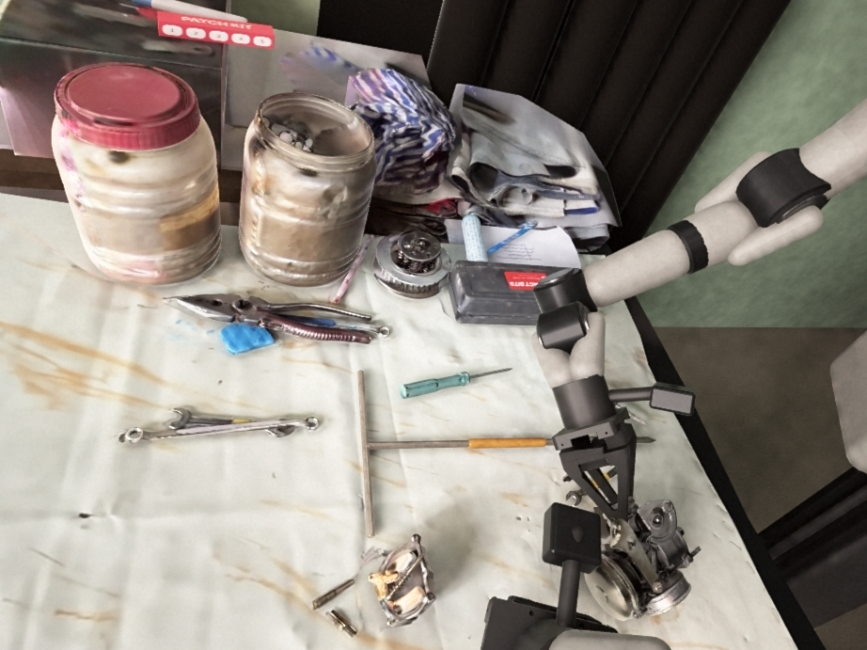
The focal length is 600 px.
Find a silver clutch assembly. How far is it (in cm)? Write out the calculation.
Location: (413, 277)
Endpoints: (376, 254), (448, 274)
Span in the image = sqrt((448 - 376)^2 + (274 - 254)^2) = 75 px
Physical span: about 10.1 cm
Distance from the camera = focal length * physical span / span in the image = 600 * 10.1 / 75 = 80.8 cm
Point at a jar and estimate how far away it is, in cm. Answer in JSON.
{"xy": [131, 198], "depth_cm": 60.6}
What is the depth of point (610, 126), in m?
1.350
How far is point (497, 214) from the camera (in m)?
0.966
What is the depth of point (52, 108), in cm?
69.1
